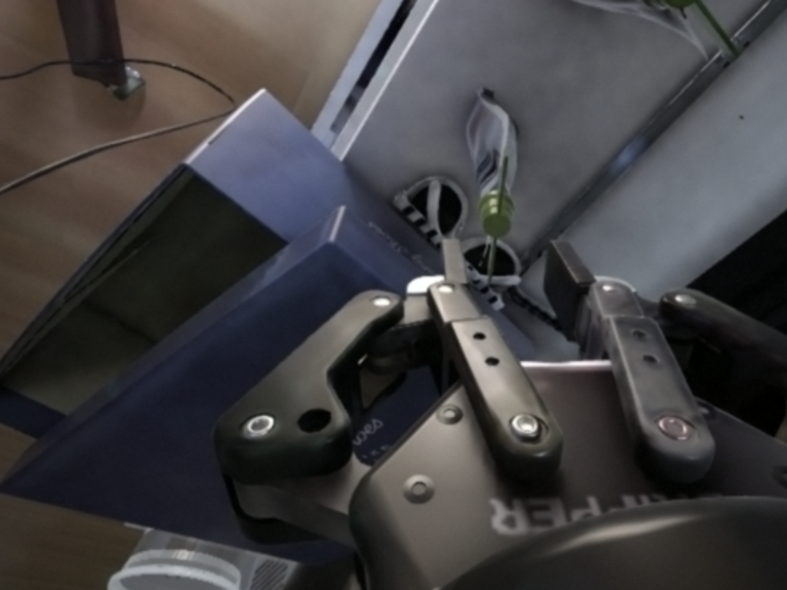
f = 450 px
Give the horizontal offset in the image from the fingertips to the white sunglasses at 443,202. 0.018m left.
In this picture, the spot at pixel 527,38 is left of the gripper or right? Right.
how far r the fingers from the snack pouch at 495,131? About 0.084m.
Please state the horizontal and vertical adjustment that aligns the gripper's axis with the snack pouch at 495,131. 0.005m right, 0.037m up.
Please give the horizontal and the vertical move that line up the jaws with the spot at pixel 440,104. 0.020m left, 0.041m up.
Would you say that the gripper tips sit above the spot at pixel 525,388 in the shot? Yes.
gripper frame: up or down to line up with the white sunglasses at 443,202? Down.
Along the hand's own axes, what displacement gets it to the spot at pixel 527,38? 0.032m right, 0.079m up, 0.146m forward.
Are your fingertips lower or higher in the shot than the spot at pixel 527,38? Lower.
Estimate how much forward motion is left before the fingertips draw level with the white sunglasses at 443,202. About 0.162m.
